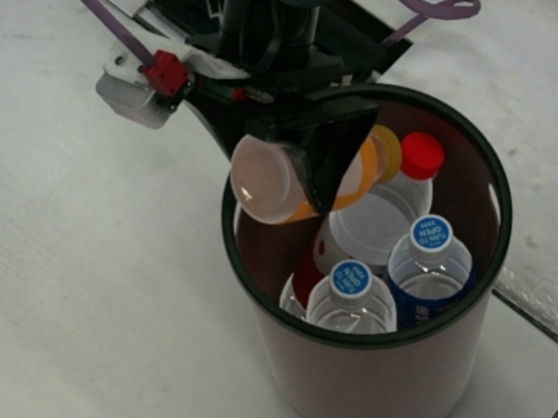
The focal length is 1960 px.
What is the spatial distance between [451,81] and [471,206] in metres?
0.245

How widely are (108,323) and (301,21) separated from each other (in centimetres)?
48.0

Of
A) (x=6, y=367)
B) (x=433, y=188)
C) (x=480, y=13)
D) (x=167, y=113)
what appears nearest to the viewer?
(x=167, y=113)

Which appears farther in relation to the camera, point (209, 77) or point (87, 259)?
point (87, 259)

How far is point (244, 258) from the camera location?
1404 mm

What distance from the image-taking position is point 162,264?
1596 millimetres

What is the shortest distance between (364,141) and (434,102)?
0.489ft

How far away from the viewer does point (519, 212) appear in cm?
158.6

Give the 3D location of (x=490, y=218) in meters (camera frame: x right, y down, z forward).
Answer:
(0.150, 0.007, 1.386)

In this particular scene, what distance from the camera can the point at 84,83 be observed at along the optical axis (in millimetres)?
1677

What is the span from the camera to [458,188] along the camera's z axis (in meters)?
1.424

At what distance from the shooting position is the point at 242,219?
1386 mm

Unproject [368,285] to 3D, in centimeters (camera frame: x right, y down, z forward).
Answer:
(6.1, 5.3, 134.0)

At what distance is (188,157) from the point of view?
163.9cm

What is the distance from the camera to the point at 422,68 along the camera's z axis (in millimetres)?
1650

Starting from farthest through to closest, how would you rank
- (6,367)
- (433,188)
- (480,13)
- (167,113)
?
(480,13) > (6,367) > (433,188) > (167,113)

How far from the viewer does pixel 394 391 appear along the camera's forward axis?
1.392 m

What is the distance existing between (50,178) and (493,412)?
419mm

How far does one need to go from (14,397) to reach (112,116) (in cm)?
26.3

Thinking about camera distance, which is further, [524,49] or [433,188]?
[524,49]

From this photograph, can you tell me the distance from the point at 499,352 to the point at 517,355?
0.014 metres

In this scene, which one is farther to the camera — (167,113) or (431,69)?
(431,69)

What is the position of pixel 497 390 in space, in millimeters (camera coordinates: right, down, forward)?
(171, 142, 1531)
